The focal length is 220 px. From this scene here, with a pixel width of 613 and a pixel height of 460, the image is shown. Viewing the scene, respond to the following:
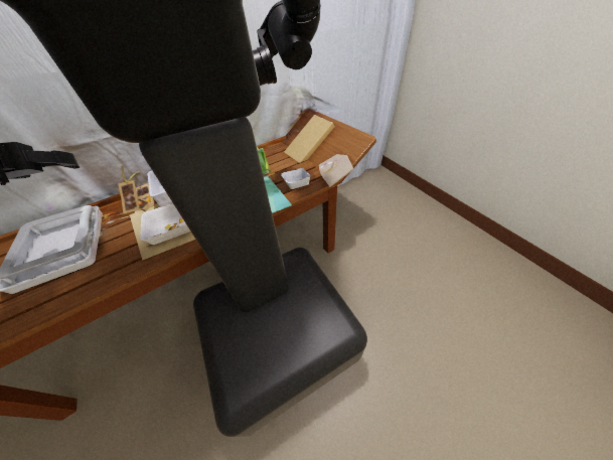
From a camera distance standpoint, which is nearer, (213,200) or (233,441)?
(213,200)

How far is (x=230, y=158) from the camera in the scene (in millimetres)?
395

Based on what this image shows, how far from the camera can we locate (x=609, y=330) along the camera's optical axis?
85.0cm

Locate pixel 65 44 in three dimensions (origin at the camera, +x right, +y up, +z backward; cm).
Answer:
(-25.2, 19.4, -24.0)

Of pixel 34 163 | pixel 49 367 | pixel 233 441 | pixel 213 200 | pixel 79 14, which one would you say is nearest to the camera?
pixel 79 14

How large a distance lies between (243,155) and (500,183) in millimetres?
1277

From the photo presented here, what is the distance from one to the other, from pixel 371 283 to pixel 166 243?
0.858 metres

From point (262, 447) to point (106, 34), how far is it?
1.001 m

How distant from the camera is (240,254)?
553mm

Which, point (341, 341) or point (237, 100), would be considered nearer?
point (237, 100)

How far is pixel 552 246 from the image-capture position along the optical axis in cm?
99.7

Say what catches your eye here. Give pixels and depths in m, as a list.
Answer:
- shallow plastic tray (4, 270): 0.607 m
- tan card sheet (155, 249): 0.697 m
- small plastic basket (297, 177): 0.900 m

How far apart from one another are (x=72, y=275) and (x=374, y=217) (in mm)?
1318

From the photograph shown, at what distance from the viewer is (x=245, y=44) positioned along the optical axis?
0.312 m

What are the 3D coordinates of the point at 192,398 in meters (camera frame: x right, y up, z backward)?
(-0.401, -0.597, -0.800)

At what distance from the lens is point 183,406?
0.786m

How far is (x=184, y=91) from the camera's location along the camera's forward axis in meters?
0.304

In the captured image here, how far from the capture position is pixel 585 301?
3.059 ft
